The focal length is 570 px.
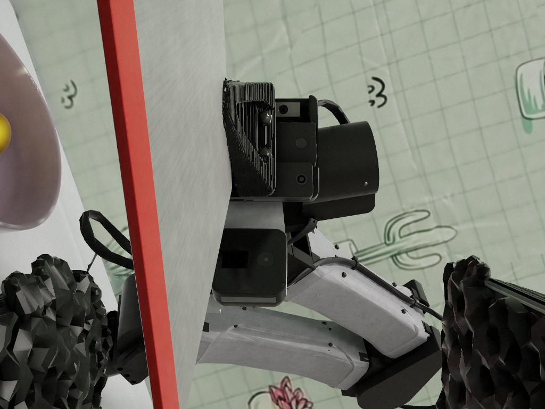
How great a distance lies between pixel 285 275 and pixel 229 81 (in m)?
0.108

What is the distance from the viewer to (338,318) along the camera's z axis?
21.52 inches

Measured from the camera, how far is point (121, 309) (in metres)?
0.537

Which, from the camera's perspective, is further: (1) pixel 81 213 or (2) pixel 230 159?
(1) pixel 81 213

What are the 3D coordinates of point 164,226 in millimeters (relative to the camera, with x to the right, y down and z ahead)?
(-26, 5, 136)

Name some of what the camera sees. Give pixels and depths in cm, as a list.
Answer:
- thin rectangular panel (176,229): 15.1 cm

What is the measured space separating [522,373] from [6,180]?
1.941ft

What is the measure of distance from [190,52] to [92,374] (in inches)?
4.87

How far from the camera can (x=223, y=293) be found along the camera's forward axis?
1.013 feet

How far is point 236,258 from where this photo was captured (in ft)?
1.134

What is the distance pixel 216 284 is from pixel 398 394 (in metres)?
0.383

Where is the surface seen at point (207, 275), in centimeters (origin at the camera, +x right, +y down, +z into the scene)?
(-2.4, 2.6, 21.0)

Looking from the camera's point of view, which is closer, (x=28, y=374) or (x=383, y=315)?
(x=28, y=374)

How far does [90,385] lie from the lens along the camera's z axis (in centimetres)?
7.0

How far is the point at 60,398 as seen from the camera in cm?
6.1

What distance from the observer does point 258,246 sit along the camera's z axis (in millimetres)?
323

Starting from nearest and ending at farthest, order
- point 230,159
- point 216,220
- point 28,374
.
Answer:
1. point 28,374
2. point 216,220
3. point 230,159

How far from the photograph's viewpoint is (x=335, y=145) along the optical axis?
416 millimetres
